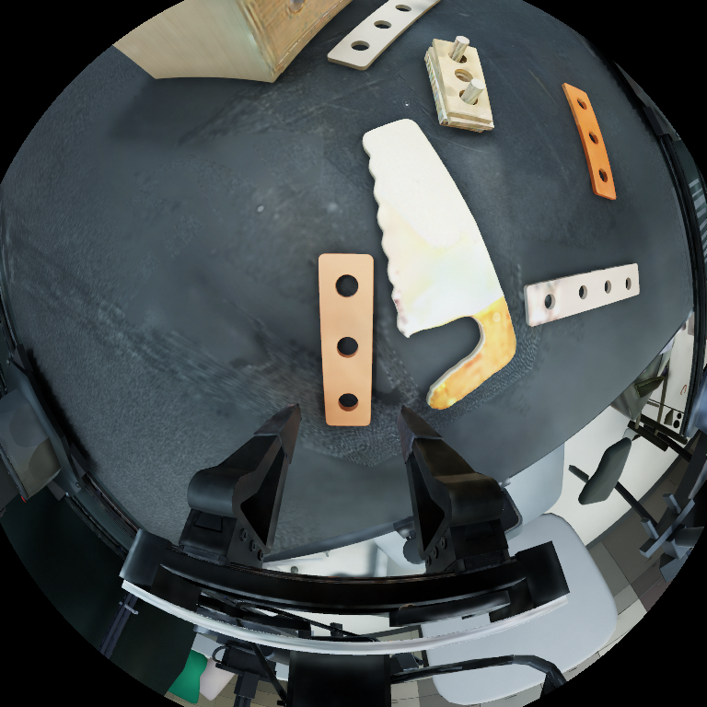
How much distance separates the camera from the flat wooden strip at (345,57)? Answer in centimeters. Just the number. Answer: 10.0
For the log: distance between the flat wooden strip at (345,57) and the orange flat strip at (608,187)? Answer in centimeters. Just the number. Answer: 22.2
which of the wooden block at (446,63) and the orange flat strip at (608,187) does the camera see from farther away Answer: orange flat strip
What's the depth to pixel (255,277)? Answer in centimeters. Just the number. Answer: 15.2
the camera and pixel (292,292) less than 30 centimetres apart? Answer: yes
